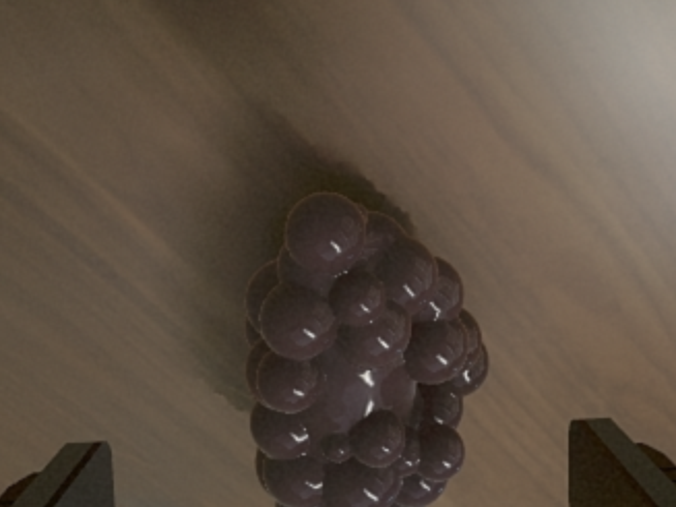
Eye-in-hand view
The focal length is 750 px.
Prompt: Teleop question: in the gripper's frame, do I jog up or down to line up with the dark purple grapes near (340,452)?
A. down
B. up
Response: A

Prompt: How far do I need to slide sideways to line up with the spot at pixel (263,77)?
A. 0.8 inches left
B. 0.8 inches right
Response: A

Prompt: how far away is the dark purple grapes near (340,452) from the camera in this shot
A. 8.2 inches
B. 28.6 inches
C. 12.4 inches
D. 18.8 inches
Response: A

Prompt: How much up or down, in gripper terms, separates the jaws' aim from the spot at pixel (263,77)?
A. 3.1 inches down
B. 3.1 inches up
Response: B

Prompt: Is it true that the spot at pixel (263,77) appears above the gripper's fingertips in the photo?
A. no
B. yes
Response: B

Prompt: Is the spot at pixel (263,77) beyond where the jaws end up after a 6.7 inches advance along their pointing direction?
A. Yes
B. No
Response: B

